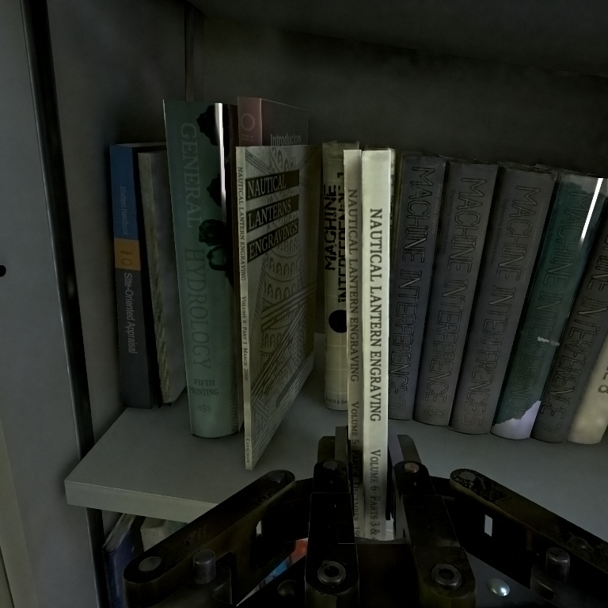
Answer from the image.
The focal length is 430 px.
How far to go forward till I'm level with the thin journal at (x=265, y=290)? Use a full sentence.
Answer: The forward distance from the fingertips along the gripper's axis to the thin journal at (x=265, y=290) is 13.7 cm.
Move the end effector until it points at the thin journal at (x=265, y=290) — how far in each direction, sideways and vertical? Use a full sentence.
Answer: The planar move that aligns the end effector with the thin journal at (x=265, y=290) is 6.7 cm to the left and 5.7 cm up.
Tell the distance of the fingers tips to pixel (x=99, y=169). Use a full sentence.
Answer: From the fingertips, the distance to pixel (x=99, y=169) comes to 27.8 cm.
Depth reading at pixel (x=162, y=130)? Use a full sentence.
Answer: The depth of pixel (x=162, y=130) is 41.0 cm.
Gripper needs to face pixel (x=162, y=130). What's the shift across and up/down? Use a full sentence.
Answer: To center pixel (x=162, y=130) on the tool axis, the gripper moves 17.9 cm to the left and 19.8 cm up.
